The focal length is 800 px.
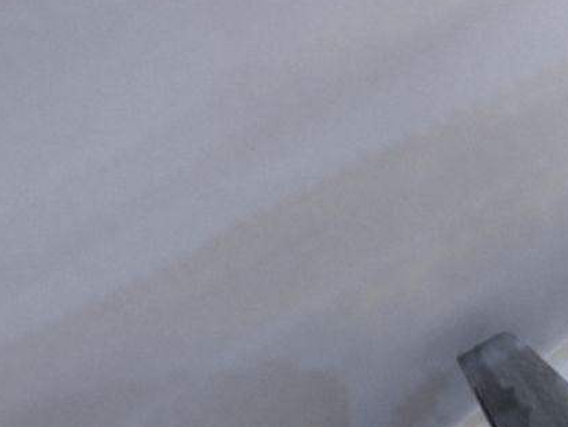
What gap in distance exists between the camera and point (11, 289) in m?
0.126

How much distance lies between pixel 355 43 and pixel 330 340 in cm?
5.3

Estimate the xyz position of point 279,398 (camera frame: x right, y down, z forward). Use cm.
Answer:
(-0.1, 3.4, 14.5)

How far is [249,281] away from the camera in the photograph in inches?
5.40

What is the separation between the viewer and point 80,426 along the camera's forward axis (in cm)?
13.0

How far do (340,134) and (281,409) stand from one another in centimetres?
5.1

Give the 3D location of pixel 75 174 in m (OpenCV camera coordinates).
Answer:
(-0.032, -0.006, 0.129)

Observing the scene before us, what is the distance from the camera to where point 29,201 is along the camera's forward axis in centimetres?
12.7

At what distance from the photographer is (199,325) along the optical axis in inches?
5.31

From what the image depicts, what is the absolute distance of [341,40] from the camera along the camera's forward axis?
0.142 metres

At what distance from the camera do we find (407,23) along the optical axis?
145 millimetres

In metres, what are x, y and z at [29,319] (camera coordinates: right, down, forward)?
(-0.039, 0.017, 0.126)

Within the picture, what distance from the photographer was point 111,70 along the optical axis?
133mm

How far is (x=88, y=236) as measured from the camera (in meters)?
0.129
